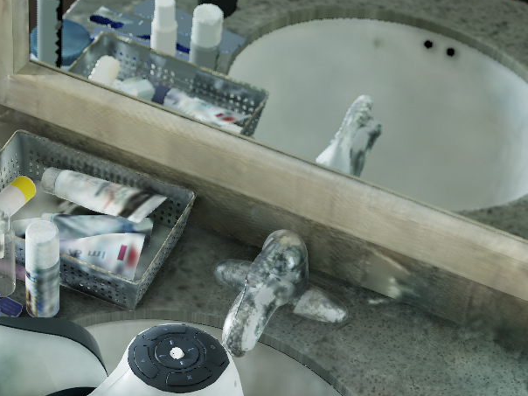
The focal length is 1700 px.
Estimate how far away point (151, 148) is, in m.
1.862
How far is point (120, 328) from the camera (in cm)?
185.5
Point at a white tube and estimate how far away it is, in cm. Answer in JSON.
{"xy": [115, 194], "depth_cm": 187.8}
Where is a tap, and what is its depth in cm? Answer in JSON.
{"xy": [274, 255], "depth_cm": 173.7}
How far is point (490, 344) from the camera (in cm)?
182.8
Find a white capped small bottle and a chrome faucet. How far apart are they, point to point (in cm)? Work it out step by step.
White capped small bottle: at (39, 297), depth ~ 179.0 cm
Chrome faucet: at (270, 297), depth ~ 176.0 cm
Difference in the image plane ~ 24.1 cm
Depth difference = 179.0 - 176.0 = 3.0 cm
Straight-line distance = sqrt(difference in the image plane**2 + depth difference**2) = sqrt(24.1**2 + 3.0**2) = 24.3 cm
